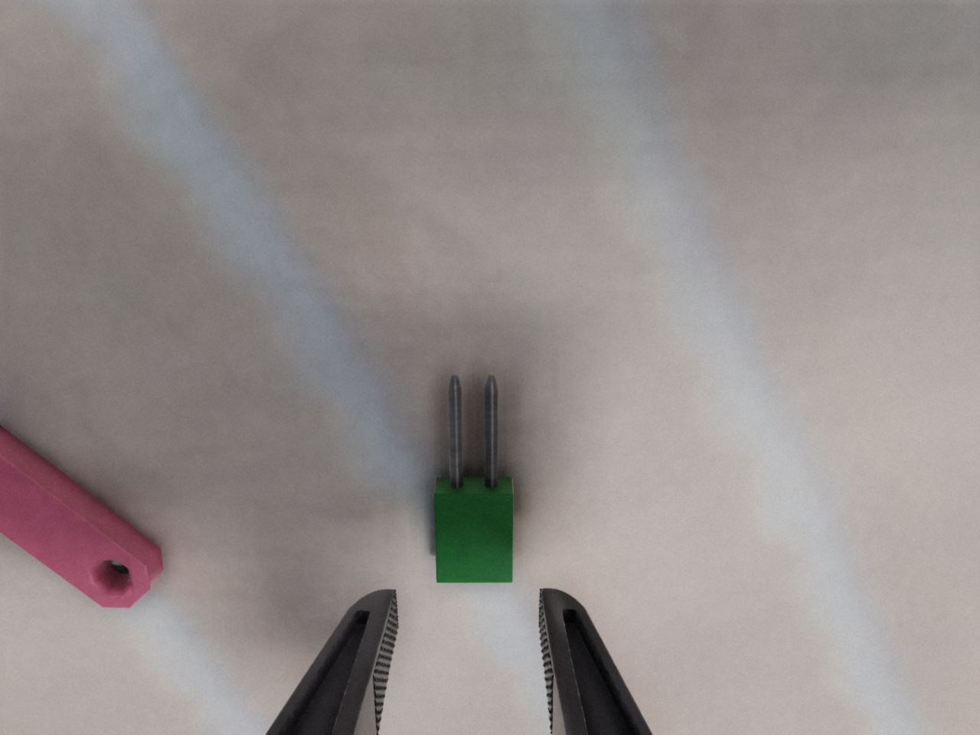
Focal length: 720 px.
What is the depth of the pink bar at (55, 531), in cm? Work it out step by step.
Actual size ≈ 1.9 cm
Edge pixels: (36, 558), (87, 491)
Size in pixels = √((87 − 36)² + (558 − 491)²) = 84 px
Distance from the camera = focal length × actual size ÷ size in pixels = 720 × 1.9 ÷ 84 = 16.3 cm
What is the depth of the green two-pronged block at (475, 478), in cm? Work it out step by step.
Actual size ≈ 1.8 cm
Edge pixels: (436, 478), (512, 478)
Size in pixels = 512 − 436 = 76 px
Distance from the camera = focal length × actual size ÷ size in pixels = 720 × 1.8 ÷ 76 = 17.1 cm
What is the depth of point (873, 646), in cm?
18.9
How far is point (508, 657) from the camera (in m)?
0.19
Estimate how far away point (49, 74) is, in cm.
13.7
